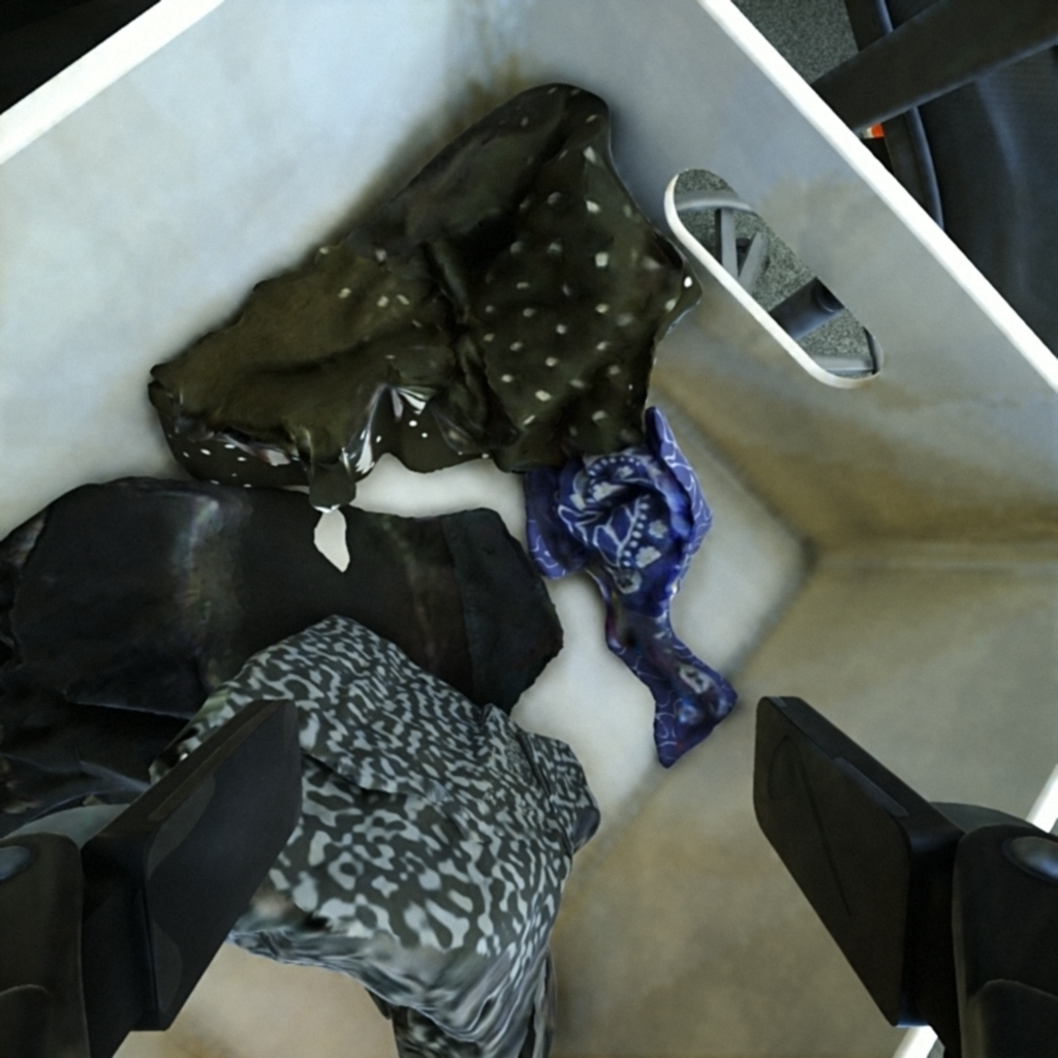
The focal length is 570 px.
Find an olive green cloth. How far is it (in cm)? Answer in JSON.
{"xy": [408, 338], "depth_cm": 24.1}
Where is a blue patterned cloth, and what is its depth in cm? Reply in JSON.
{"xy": [660, 504], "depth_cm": 24.7}
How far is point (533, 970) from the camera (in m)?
0.180
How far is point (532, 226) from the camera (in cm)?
20.1
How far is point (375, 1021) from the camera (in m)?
0.254
